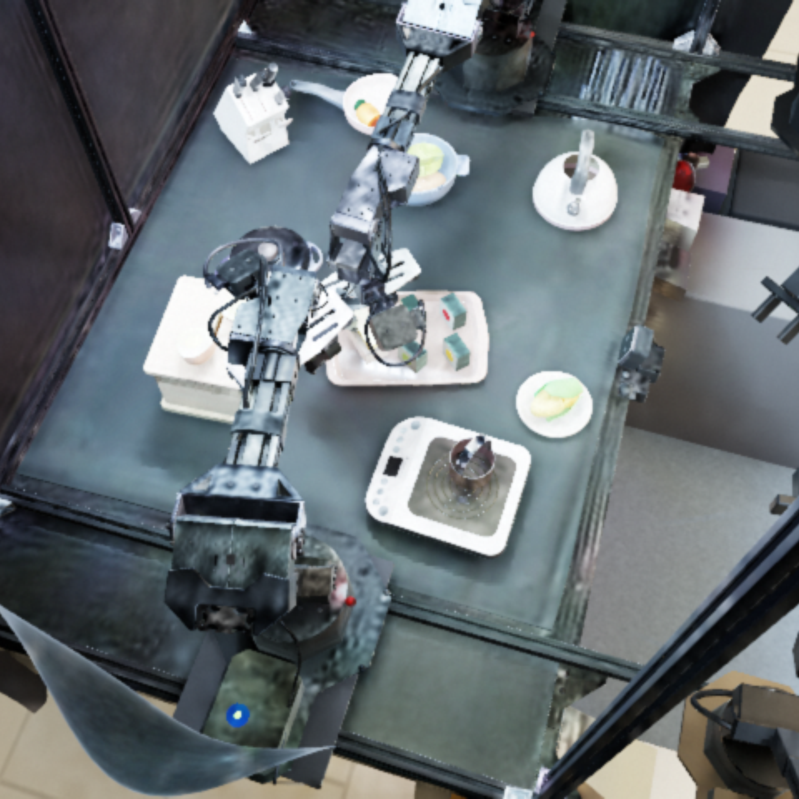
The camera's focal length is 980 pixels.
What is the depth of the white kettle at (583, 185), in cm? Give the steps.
Actual size: about 11.6 cm
Edge pixels: (546, 221), (605, 164)
Size in the image = sqrt((605 - 546)^2 + (221 - 164)^2) = 82 px
Distance = focal length * actual size / size in the image = 980 * 11.6 / 82 = 138.6 cm
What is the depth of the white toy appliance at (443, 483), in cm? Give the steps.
Actual size: about 18.4 cm
Edge pixels: (377, 462), (517, 507)
Size in the image = sqrt((517 - 377)^2 + (507 - 462)^2) = 147 px
Distance = focal length * actual size / size in the image = 980 * 18.4 / 147 = 122.7 cm
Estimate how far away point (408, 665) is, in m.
1.145
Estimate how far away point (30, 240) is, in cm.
122.2
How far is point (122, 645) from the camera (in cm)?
116.7
